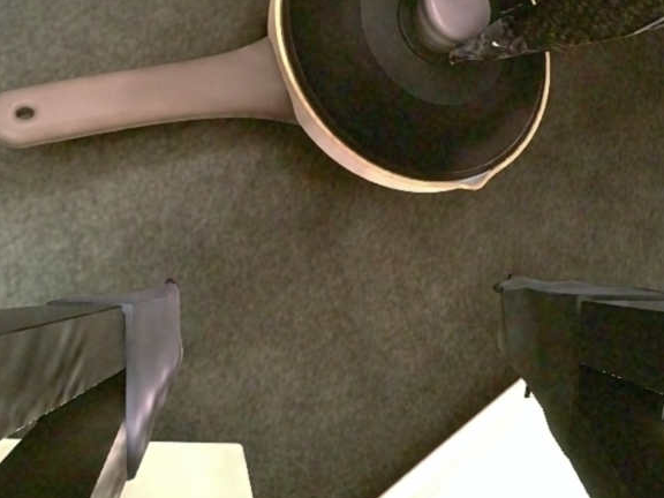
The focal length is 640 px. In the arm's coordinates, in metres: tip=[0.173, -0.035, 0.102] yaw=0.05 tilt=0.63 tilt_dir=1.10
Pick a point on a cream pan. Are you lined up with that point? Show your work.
Cream pan: pixel (255, 73)
Spot straight below the gripper: (206, 326)
Gap right in the image ~ 0.009 m
Gap up in the image ~ 0.087 m
Image right, in the arm's axes = (cos(yaw), sin(yaw)) = (cos(0.05), sin(0.05)) = (0.999, 0.050)
Image up, in the arm's axes = (-sin(yaw), cos(yaw)) = (-0.050, 0.999)
Move = gap right * image right + gap up * image up = 0.009 * (0.999, 0.050) + 0.087 * (-0.050, 0.999) = (0.005, 0.087) m
Target = tip + move = (0.173, -0.035) + (0.005, 0.087) = (0.178, 0.052) m
Length of the move = sqrt(0.005**2 + 0.087**2) = 0.087 m
Lined up (within 0.02 m)? 0.087 >= 0.02, so no
